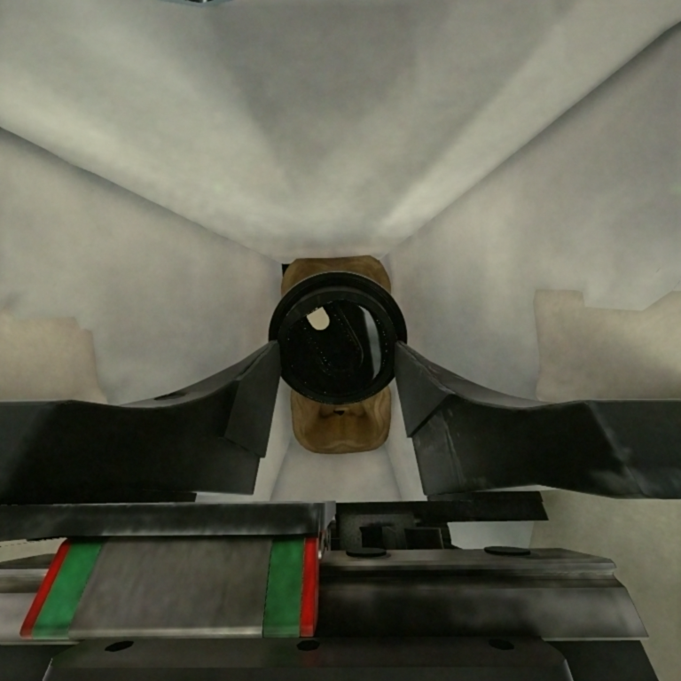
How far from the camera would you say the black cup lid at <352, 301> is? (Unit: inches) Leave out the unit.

5.3

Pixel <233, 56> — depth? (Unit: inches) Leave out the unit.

1.0

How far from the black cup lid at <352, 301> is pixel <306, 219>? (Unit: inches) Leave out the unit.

2.3

